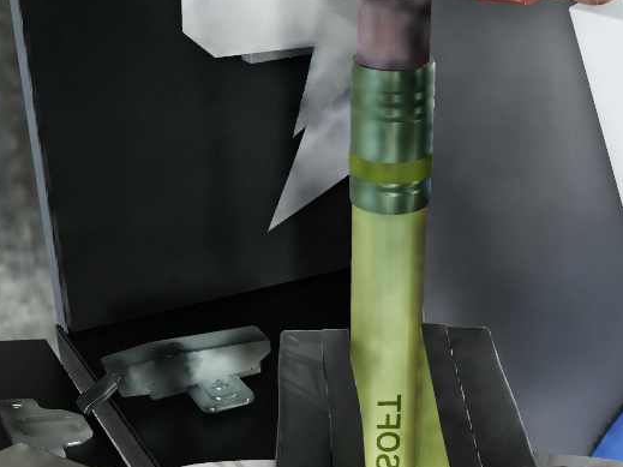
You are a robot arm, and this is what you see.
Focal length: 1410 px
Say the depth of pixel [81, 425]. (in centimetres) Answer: ~58.7 cm
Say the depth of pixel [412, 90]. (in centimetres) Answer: ~13.0 cm
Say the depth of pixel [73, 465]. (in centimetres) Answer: ~10.1 cm
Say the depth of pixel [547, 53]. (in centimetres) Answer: ~29.6 cm
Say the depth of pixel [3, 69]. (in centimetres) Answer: ~73.7 cm
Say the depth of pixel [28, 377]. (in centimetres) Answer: ~63.3 cm
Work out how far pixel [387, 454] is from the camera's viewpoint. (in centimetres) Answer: ~14.6 cm
